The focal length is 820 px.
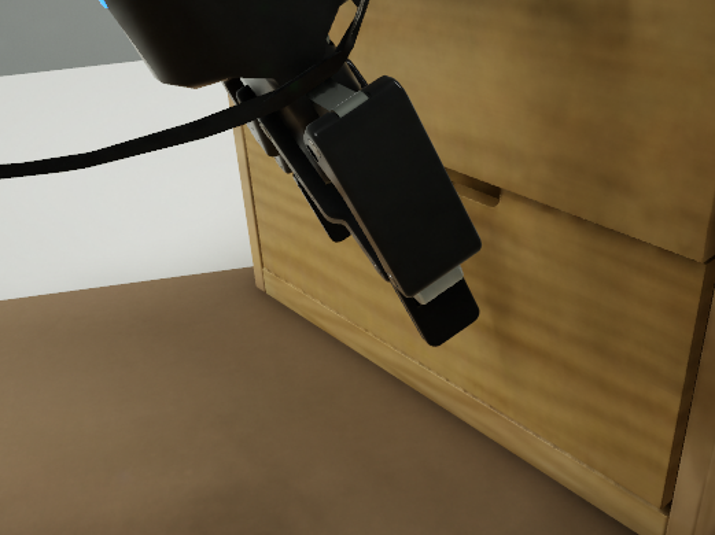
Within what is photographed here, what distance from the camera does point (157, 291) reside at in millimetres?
589

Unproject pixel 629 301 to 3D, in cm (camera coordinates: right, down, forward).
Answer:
(10.8, 1.3, 33.0)

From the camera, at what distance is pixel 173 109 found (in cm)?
93.0

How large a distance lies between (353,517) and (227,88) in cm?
21.0

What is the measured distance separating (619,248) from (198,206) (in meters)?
0.46

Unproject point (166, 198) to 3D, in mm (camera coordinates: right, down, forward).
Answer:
(-169, -61, 727)

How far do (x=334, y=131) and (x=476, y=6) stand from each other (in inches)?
5.66

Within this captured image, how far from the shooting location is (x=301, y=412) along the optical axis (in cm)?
46.6

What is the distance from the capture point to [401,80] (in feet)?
1.24

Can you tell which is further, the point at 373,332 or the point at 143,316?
the point at 143,316

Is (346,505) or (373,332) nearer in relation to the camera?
(346,505)

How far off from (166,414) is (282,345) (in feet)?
0.29

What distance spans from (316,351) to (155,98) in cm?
55.9

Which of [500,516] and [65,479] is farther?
[65,479]

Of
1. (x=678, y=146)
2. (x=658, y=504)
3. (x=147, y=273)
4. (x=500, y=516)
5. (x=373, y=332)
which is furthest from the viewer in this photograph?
(x=147, y=273)

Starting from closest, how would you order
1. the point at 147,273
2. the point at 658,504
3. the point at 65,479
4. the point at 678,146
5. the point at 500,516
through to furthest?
the point at 678,146 < the point at 658,504 < the point at 500,516 < the point at 65,479 < the point at 147,273

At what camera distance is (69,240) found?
669 millimetres

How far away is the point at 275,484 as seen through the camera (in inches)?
16.48

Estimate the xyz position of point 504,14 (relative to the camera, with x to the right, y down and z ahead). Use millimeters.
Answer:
(56, -97, 318)

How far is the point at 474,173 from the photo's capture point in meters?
0.36

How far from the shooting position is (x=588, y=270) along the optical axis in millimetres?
340

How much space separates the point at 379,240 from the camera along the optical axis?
0.743 ft

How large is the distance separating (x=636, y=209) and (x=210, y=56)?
167mm
